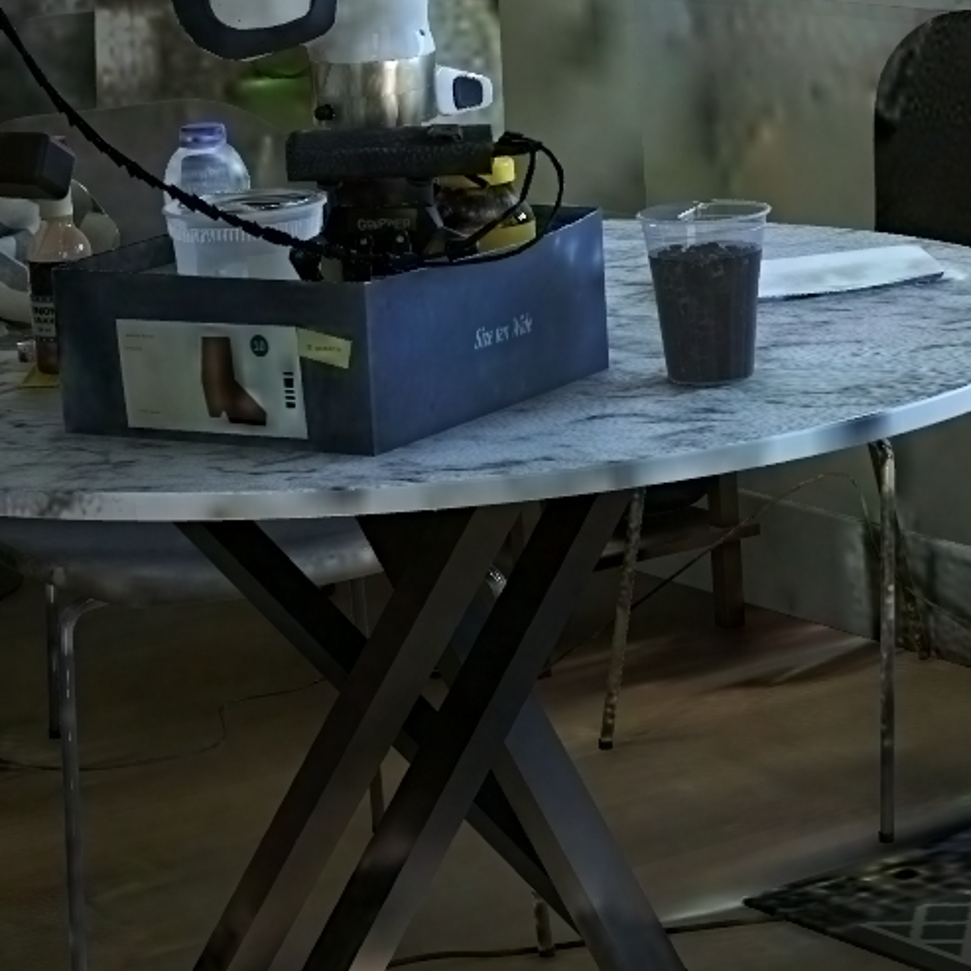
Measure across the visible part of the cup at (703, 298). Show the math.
Real span ≈ 14.1 cm
Edge pixels: (703, 198), (703, 386)
Span in the image = 386 - 198 = 188 px
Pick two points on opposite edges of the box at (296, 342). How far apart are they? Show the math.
Real span ≈ 39.3 cm
Edge pixels: (57, 359), (606, 321)
Span in the image = √((606 - 57)² + (359 - 321)²) = 550 px
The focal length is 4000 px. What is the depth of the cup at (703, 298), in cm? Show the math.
Distance from the camera = focal length · real span / span in the image = 4000 · 14.1 / 188 = 300.0 cm
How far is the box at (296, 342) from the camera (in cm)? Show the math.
Distance from the camera = focal length · real span / span in the image = 4000 · 39.3 / 550 = 285.8 cm
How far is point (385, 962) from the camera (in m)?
3.027
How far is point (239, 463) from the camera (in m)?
2.659
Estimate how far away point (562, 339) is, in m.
2.832
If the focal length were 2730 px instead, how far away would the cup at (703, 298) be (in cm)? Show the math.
Distance from the camera = focal length · real span / span in the image = 2730 · 14.1 / 188 = 204.8 cm
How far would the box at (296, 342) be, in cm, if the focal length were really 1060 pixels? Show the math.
Distance from the camera = focal length · real span / span in the image = 1060 · 39.3 / 550 = 75.7 cm
